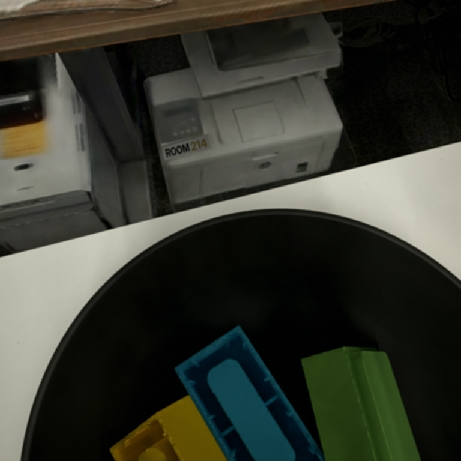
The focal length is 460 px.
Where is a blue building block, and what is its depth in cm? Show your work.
Pixel: (255, 401)
Opposite edges: (213, 437), (282, 392)
Span in pixels = √((282 - 213)² + (437 - 392)²) = 82 px
Actual span ≈ 3.1 cm
Distance = focal length · actual span / span in pixels = 460 · 3.1 / 82 = 17.4 cm
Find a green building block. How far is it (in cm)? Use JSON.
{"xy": [368, 425], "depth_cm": 16.5}
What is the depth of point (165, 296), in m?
0.197
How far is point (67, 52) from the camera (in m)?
0.732
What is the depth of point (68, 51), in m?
0.731
